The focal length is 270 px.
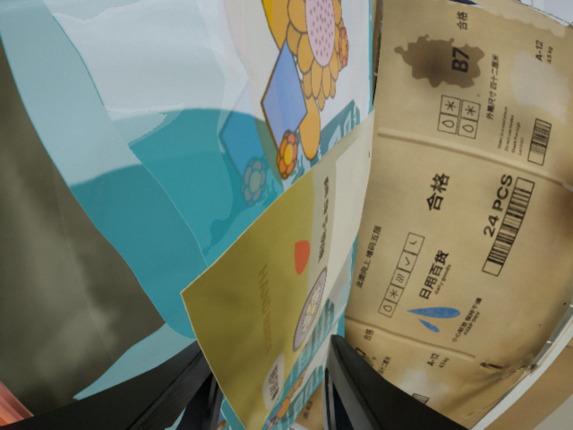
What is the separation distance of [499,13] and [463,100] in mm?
104

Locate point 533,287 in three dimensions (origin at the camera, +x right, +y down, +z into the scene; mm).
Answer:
(249, 73, 182)

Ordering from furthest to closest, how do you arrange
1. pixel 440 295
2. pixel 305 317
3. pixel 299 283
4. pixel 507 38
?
pixel 440 295 > pixel 507 38 > pixel 305 317 > pixel 299 283

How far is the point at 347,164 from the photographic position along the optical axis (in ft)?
0.443

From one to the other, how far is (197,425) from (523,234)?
0.939ft

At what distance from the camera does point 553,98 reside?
0.137 meters

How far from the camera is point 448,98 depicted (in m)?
0.202

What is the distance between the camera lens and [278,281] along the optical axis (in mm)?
74

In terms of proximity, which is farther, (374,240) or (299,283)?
(374,240)

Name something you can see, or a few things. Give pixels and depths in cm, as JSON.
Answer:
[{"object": "yellow mirror package", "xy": [248, 327], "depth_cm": 6.2}]

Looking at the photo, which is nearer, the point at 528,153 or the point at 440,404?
the point at 528,153

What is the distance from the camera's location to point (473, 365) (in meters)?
0.235

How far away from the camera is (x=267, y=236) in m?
0.062

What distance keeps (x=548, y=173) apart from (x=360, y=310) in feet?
0.875

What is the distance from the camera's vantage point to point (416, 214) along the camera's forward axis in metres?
0.250

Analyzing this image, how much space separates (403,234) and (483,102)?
157 mm

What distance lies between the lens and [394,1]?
0.648ft

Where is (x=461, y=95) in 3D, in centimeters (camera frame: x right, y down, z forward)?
(16.1, -11.0, 19.3)
